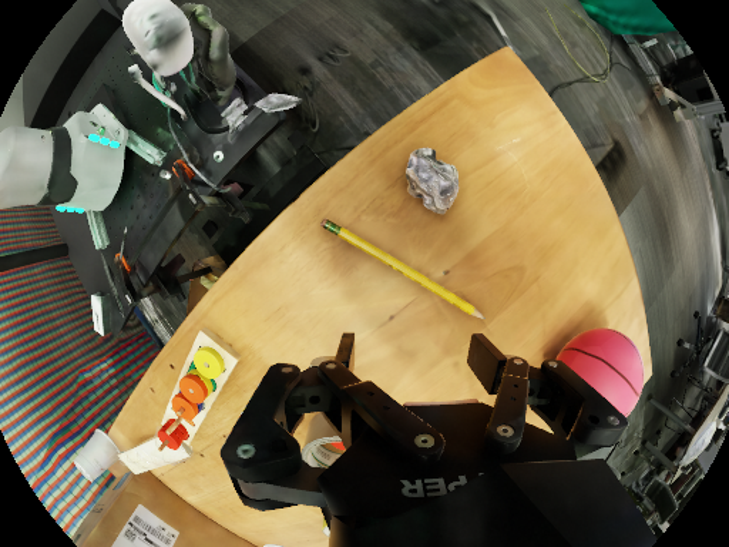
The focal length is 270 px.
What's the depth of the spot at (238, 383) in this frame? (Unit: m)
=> 0.278 metres
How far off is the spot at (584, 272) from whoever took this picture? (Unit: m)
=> 0.247 metres
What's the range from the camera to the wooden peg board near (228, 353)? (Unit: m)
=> 0.255 metres
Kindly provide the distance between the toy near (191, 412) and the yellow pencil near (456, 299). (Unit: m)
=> 0.325 metres
